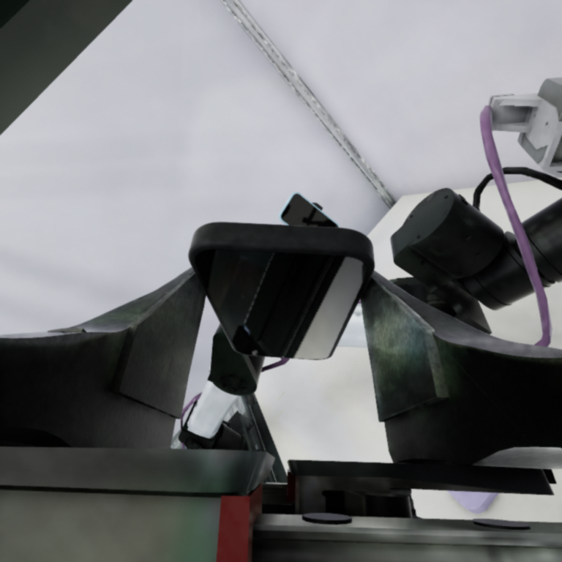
1. Quick one: depth of the black phone near (277, 315)?
about 6.6 inches
2. Compared with the point at (326, 250), is the point at (170, 271) closer to the camera? Write 1 for yes and 0 for no.
0
3. So how far away from us is the point at (507, 454) in this picture?
about 2.4 inches
